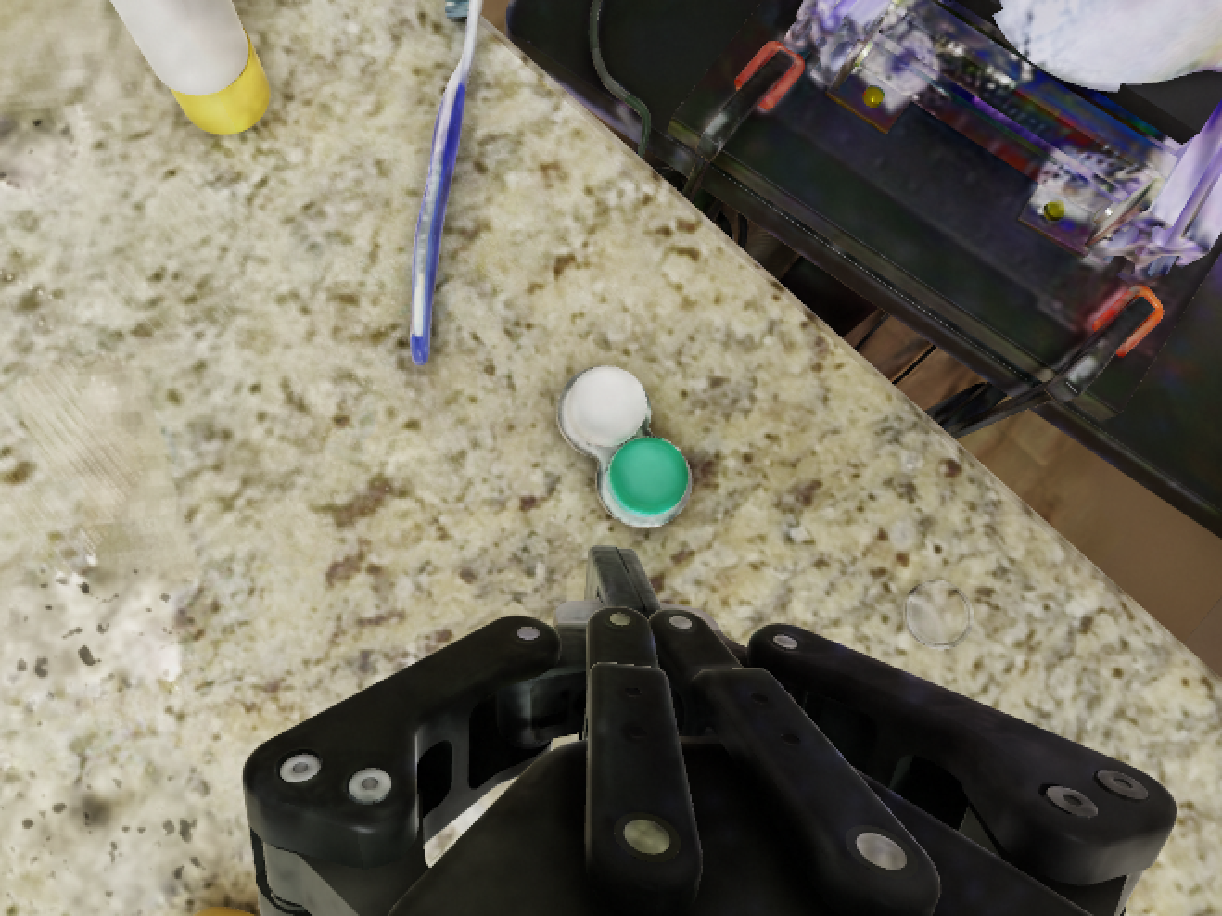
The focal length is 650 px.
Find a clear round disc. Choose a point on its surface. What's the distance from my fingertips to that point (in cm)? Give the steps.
Where the fingertips would meet: pixel (609, 579), depth ≈ 17.2 cm
Clear round disc: pixel (941, 623), depth ≈ 25.2 cm
Forward = object depth - fingertip depth = 25.2 - 17.2 = 8.0 cm
Right of the fingertips ≈ 14.0 cm
Down from the fingertips ≈ 2.3 cm
Total distance = √(forward² + right² + down²) = √(8.0² + 14.0² + 2.3²) = 16.3 cm
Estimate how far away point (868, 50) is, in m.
0.38
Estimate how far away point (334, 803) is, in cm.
8.0
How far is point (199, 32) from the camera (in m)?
0.23
